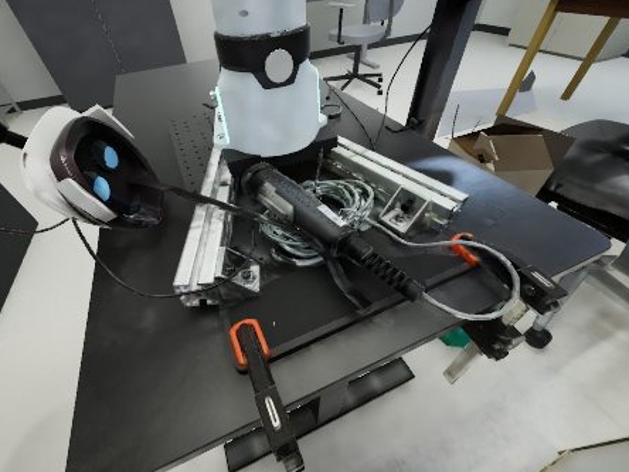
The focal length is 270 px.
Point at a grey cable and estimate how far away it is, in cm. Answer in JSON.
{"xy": [350, 218], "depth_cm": 33.1}
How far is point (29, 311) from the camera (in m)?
1.142
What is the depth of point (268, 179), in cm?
34.7
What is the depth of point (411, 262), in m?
0.308
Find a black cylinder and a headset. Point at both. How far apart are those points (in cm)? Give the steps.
Black cylinder: at (327, 230), depth: about 29.5 cm
Headset: at (80, 179), depth: about 27.9 cm
Difference across the image: about 26.2 cm
Depth difference = 29.5 - 27.9 = 1.6 cm
Total distance = sqrt(difference across the image^2 + depth difference^2) = sqrt(26.2^2 + 1.6^2) = 26.2 cm
